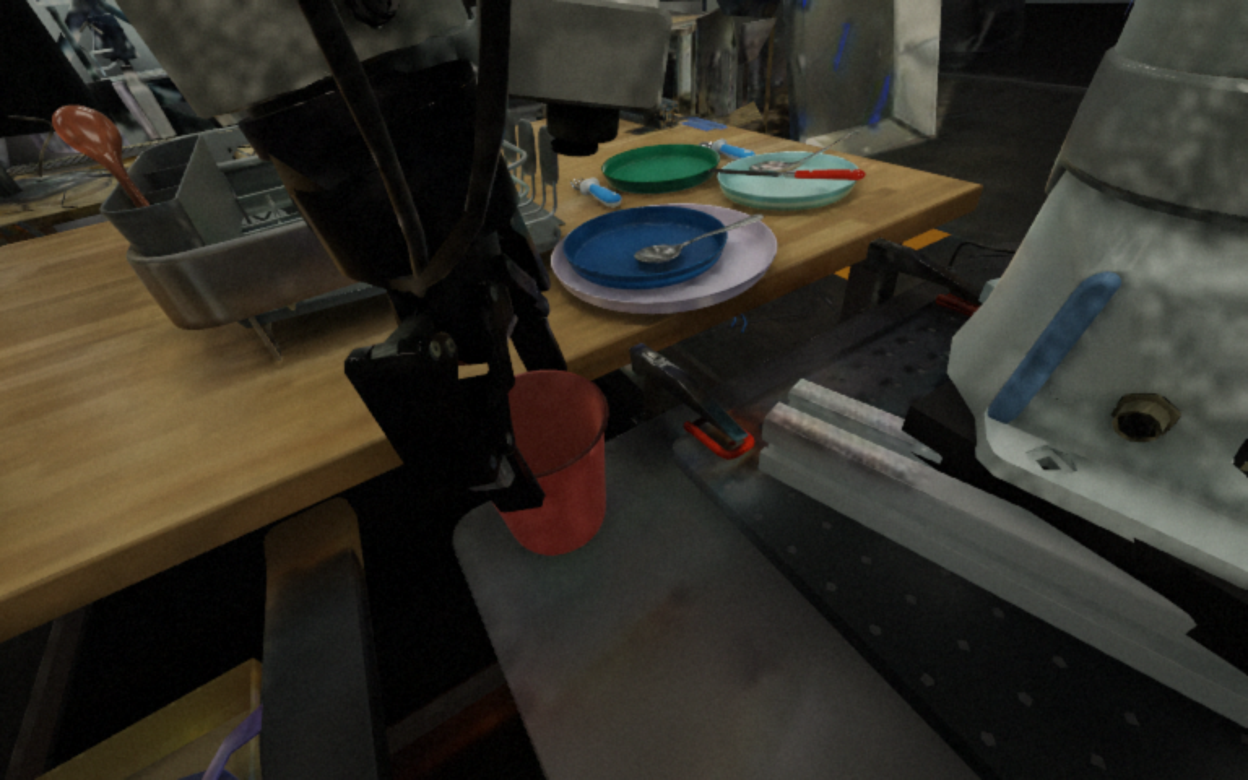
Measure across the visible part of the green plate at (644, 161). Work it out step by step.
Physical size ~ 16.9 cm
Edge pixels: (601, 169), (708, 169)
Size in pixels = 708 - 601 = 107 px
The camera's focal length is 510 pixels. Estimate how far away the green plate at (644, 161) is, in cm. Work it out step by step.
Distance from the camera = focal length * physical size / size in pixels = 510 * 16.9 / 107 = 80.6 cm
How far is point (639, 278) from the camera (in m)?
0.508
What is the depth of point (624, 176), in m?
0.816
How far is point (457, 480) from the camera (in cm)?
17.8
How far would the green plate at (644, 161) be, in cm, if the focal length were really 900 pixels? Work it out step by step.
Distance from the camera = focal length * physical size / size in pixels = 900 * 16.9 / 107 = 142.1 cm
